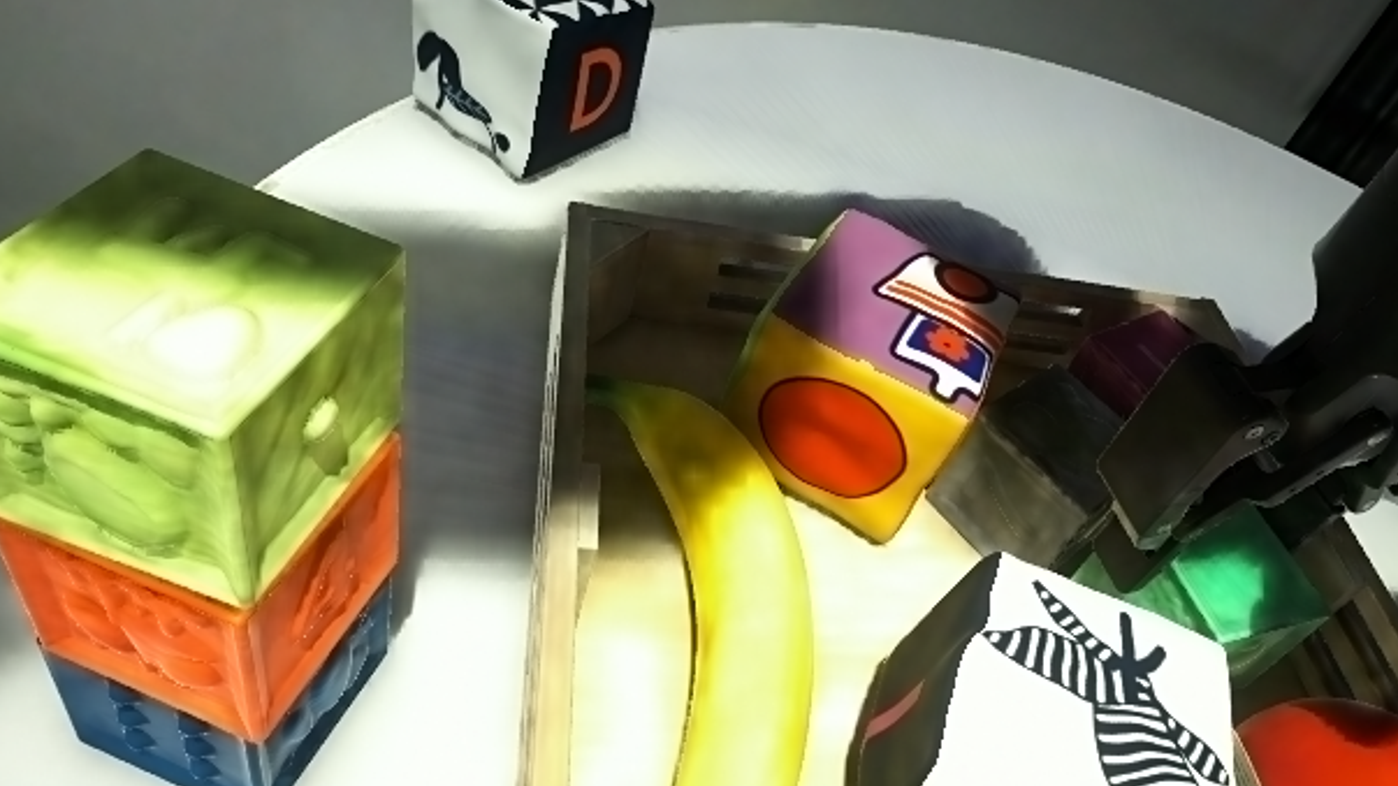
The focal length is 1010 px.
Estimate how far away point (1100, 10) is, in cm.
110.0
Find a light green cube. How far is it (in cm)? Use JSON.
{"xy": [230, 425], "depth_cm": 15.8}
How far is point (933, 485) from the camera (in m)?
0.393
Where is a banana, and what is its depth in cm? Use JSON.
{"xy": [731, 552], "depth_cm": 31.4}
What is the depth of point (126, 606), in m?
0.203
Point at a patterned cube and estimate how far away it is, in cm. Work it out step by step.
Pixel: (520, 84)
Endpoints: (412, 48), (646, 48)
Size in the image = 646 − 412 = 234 px
Actual size ≈ 10.6 cm
Depth = focal length × actual size ÷ size in the image = 1010 × 10.6 ÷ 234 = 45.8 cm
